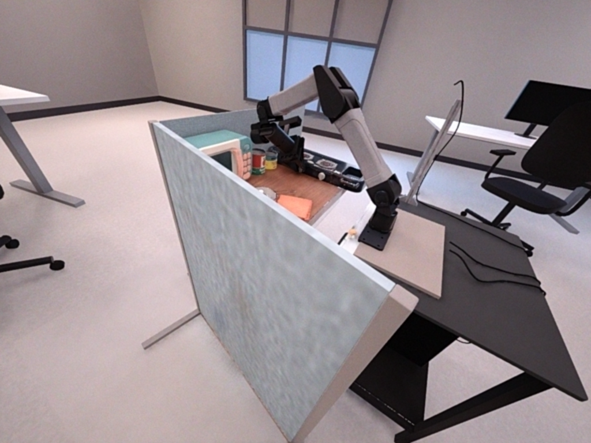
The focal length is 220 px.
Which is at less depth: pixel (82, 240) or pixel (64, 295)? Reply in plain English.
Between pixel (82, 240) and pixel (64, 295), the lens is nearest to pixel (64, 295).
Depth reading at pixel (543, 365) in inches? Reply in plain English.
In camera coordinates, pixel (543, 365) has a depth of 15.1 inches.
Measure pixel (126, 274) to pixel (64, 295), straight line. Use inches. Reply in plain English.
Pixel (126, 274) and pixel (64, 295) are 10.0 inches apart.
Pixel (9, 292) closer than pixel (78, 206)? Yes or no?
Yes
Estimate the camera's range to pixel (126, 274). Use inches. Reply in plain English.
The depth of pixel (126, 274) is 47.9 inches.
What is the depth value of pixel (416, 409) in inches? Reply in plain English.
From where the picture was taken, pixel (416, 409) is about 29.5 inches away.
